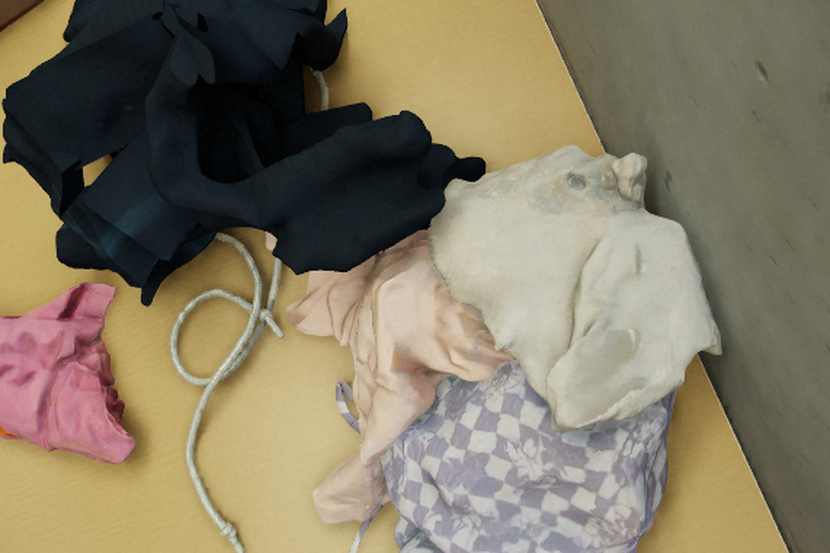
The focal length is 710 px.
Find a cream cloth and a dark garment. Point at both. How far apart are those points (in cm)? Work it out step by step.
Cream cloth: at (560, 230), depth ≈ 47.6 cm
Dark garment: at (164, 25), depth ≈ 48.1 cm
Difference in the image plane ≈ 30.2 cm
Depth difference = 48.1 - 47.6 = 0.5 cm
Distance = √(difference in the image plane² + depth difference²) = √(30.2² + 0.5²) = 30.2 cm
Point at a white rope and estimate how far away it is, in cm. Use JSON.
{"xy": [224, 527], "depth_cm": 55.4}
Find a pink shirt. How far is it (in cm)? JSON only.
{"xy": [50, 354], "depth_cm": 60.8}
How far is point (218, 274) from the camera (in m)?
0.631
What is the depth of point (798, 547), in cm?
47.6
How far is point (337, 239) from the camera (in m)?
0.487
